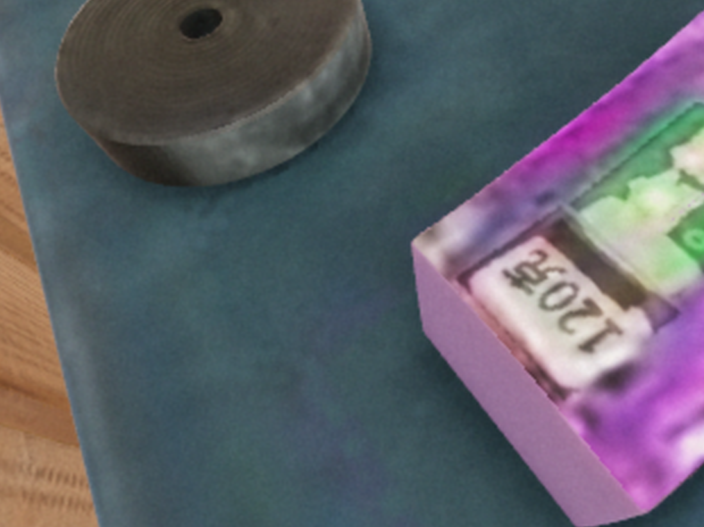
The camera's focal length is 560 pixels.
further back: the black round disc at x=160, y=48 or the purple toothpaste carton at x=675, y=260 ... The black round disc.
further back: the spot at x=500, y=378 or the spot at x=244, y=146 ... The spot at x=244, y=146.
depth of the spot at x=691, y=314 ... 2.7 inches.
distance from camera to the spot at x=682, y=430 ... 2.4 inches.
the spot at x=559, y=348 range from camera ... 2.8 inches.
